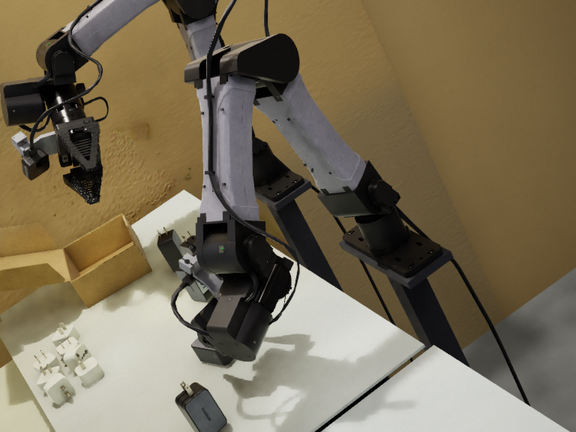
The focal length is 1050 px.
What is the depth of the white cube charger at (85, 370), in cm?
161.9
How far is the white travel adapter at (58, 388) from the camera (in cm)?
163.3
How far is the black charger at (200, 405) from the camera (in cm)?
140.0
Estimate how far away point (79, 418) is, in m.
1.58
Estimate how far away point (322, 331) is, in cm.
147.9
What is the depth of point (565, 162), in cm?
250.2
